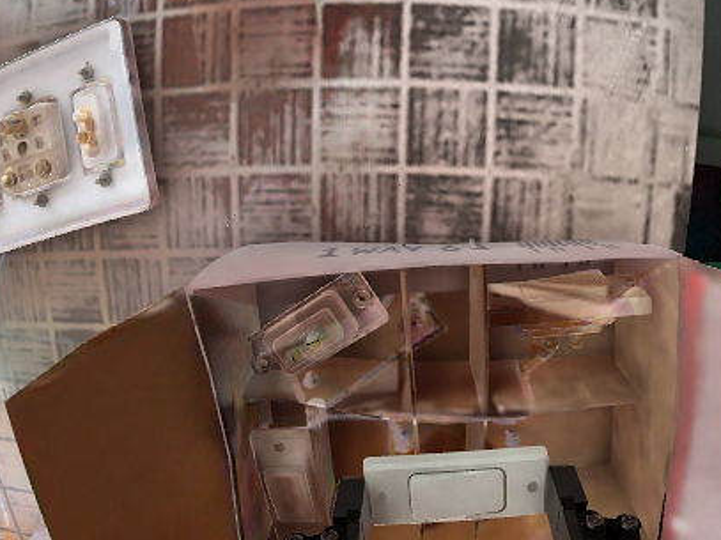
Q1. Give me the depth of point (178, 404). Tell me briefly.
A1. Point (178, 404) appears at a camera distance of 0.168 meters.

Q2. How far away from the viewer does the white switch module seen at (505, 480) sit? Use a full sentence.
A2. The estimated depth of the white switch module seen at (505, 480) from the camera is 0.164 meters.

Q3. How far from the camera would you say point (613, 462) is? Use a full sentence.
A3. From where the picture was taken, point (613, 462) is about 0.235 meters away.

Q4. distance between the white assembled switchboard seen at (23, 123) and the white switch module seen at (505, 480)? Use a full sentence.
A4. The estimated distance from the white switch module seen at (505, 480) to the white assembled switchboard seen at (23, 123) is 0.233 meters.

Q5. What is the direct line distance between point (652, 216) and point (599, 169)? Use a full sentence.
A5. A straight line from point (652, 216) to point (599, 169) would be 0.031 meters long.

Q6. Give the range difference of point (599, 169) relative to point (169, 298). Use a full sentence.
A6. Point (599, 169) sits deeper in the scene than point (169, 298), by 0.047 meters.

